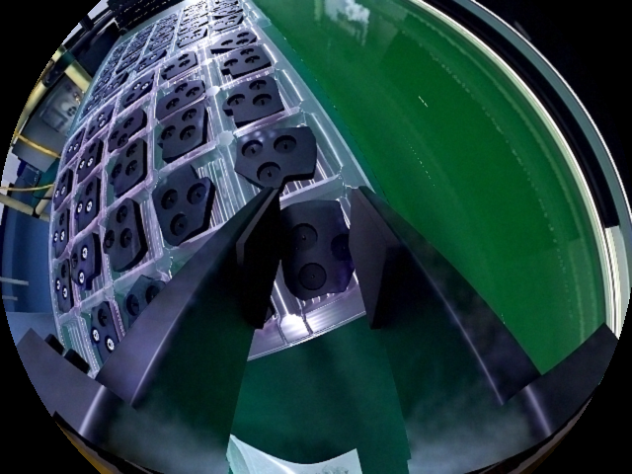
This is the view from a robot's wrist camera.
the black housing at <249, 96> observed depth: 127 mm
depth of the clear tray at <260, 19>: 163 mm
point <477, 156> camera depth: 131 mm
range to point <386, 216>: 57 mm
point <267, 263> distance from lens: 68 mm
farther from viewpoint point <159, 308> vs point <194, 100>: point <194, 100>
point <315, 383> range from camera: 98 mm
